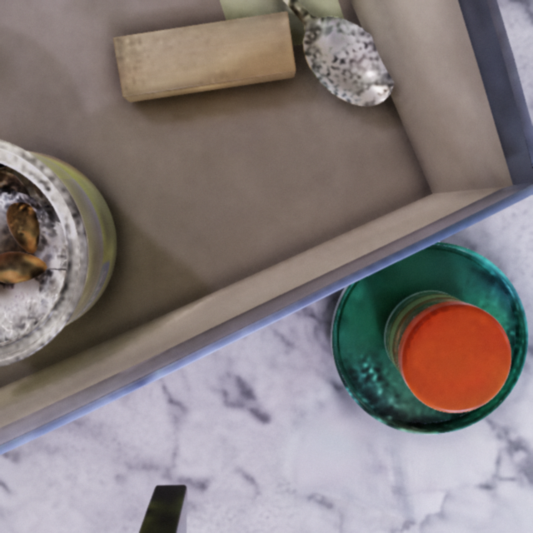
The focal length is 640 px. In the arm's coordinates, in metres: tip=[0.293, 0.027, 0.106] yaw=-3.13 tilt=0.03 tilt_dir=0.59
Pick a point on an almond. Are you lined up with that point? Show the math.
Almond: pixel (32, 266)
Where the gripper would land: (312, 363)
Gap right in the picture: about -0.116 m
Gap up in the picture: about 0.047 m
Picture right, in the arm's axes = (cos(yaw), sin(yaw)) = (cos(-3.13), sin(-3.13)) = (-1.000, -0.012)
Picture up, in the arm's axes = (-sin(yaw), cos(yaw)) = (0.012, -1.000)
Move = gap right * picture right + gap up * picture up = -0.116 * (-1.000, -0.012) + 0.047 * (0.012, -1.000) = (0.117, -0.046) m
New position = tip + move = (0.293, 0.027) + (0.117, -0.046) = (0.410, -0.019) m
Distance to move = sqrt(0.117^2 + (-0.046)^2) = 0.126 m
Lined up (within 0.02 m)? 0.126 >= 0.02, so no
